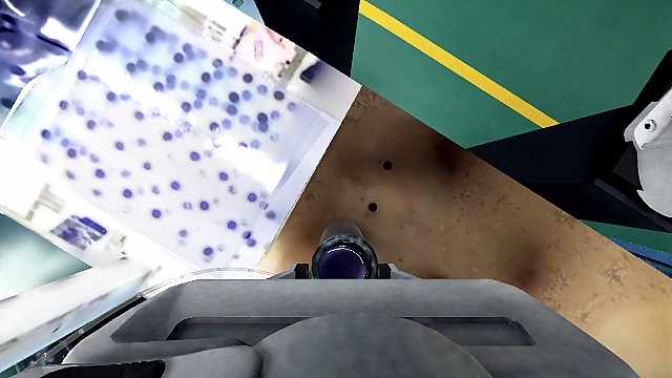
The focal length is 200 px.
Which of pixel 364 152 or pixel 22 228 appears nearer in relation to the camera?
pixel 364 152

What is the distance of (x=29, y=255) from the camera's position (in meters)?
0.317

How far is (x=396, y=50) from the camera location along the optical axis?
41.08 inches

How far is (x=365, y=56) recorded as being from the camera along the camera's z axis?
3.426ft

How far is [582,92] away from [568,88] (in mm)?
74

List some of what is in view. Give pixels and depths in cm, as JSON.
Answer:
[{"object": "housing", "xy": [339, 229], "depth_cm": 23.7}, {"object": "hose", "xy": [71, 338], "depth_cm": 13.9}, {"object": "translucent rectangular sheet", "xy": [210, 118], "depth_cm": 28.3}, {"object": "transparent sheet", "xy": [252, 258], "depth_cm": 29.4}]

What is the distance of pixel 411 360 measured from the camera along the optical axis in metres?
0.039

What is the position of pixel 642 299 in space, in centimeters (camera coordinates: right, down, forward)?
(44.8, 16.2, 29.7)

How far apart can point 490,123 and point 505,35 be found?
1.484ft

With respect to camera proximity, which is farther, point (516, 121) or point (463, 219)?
point (516, 121)

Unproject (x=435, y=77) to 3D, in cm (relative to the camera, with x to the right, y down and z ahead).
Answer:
(51.1, -57.6, 104.7)

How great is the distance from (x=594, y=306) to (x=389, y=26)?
125.0cm

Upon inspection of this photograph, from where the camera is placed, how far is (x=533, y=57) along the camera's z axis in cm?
104.4

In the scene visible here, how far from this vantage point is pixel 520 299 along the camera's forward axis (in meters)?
0.103

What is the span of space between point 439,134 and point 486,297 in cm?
24.0

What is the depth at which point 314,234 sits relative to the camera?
295 mm

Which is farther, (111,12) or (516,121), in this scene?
(516,121)

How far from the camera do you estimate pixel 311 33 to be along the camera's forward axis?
0.349 m
